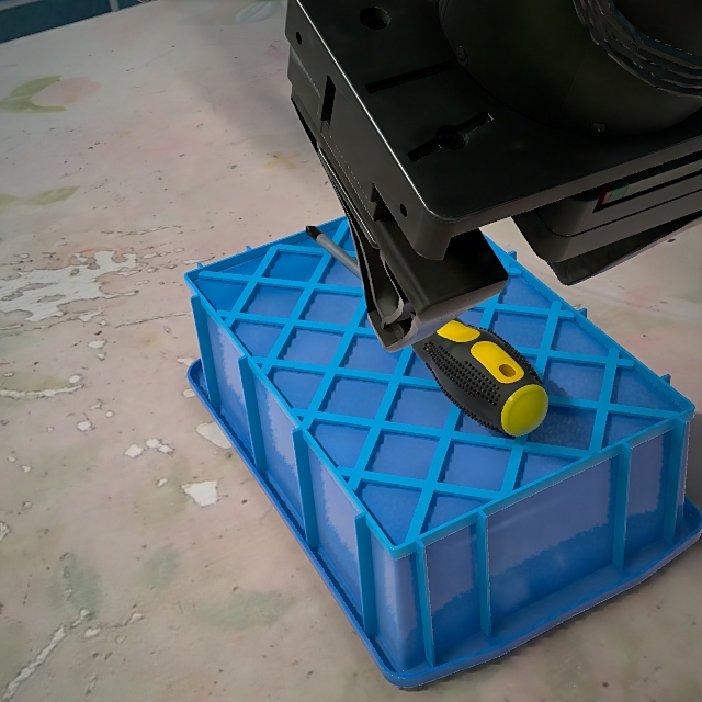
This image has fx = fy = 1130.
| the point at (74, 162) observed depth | 68.0 centimeters |
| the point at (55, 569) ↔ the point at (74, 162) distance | 32.3 centimeters |
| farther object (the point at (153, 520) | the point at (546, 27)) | the point at (153, 520) |
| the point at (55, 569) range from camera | 43.0 centimeters |
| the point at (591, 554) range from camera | 39.7 centimeters |
